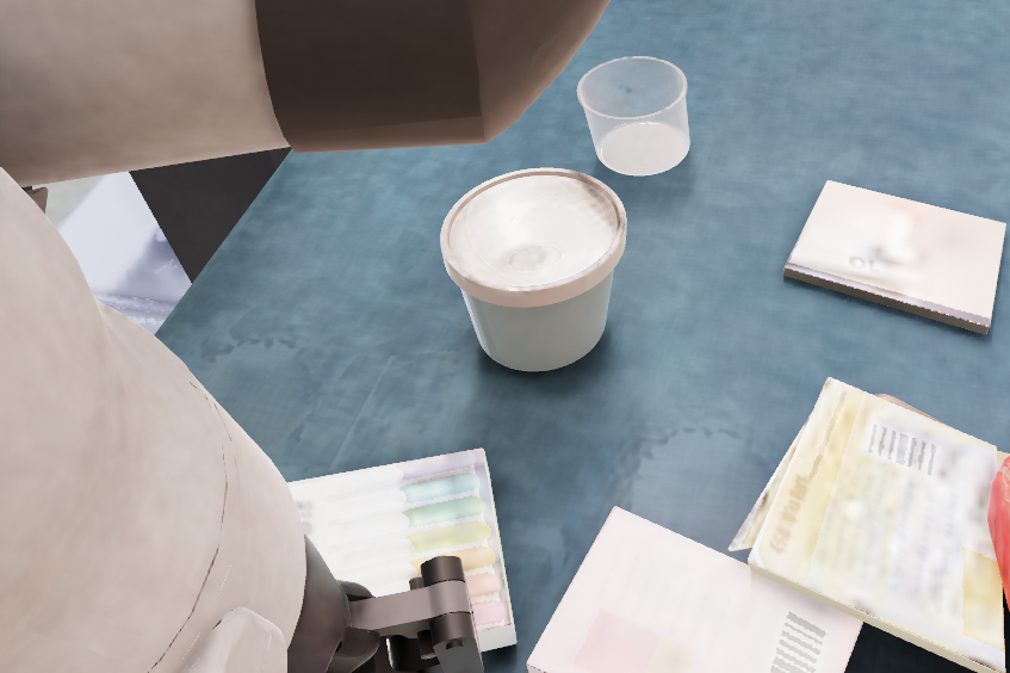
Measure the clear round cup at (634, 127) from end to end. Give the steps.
Actual span ≈ 6.8 cm
Endpoints: (631, 56), (636, 175)
Apparent span = √((636 - 631)² + (175 - 56)²) = 119 px
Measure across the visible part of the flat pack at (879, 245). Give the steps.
Actual span ≈ 9.8 cm
Endpoints: (805, 224), (996, 279)
Apparent span = √((996 - 805)² + (279 - 224)²) = 199 px
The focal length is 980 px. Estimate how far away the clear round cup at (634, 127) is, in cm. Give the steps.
Depth = focal length × actual span / apparent span = 980 × 6.8 / 119 = 56.0 cm
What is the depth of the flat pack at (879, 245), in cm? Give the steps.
Depth = focal length × actual span / apparent span = 980 × 9.8 / 199 = 48.3 cm
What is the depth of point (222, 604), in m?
0.17
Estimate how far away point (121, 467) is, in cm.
14.1
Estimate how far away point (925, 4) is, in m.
0.64
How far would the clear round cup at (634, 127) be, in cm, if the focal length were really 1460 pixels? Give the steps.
Depth = focal length × actual span / apparent span = 1460 × 6.8 / 119 = 83.4 cm
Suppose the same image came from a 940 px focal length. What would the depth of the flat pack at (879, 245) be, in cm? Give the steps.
Depth = focal length × actual span / apparent span = 940 × 9.8 / 199 = 46.3 cm
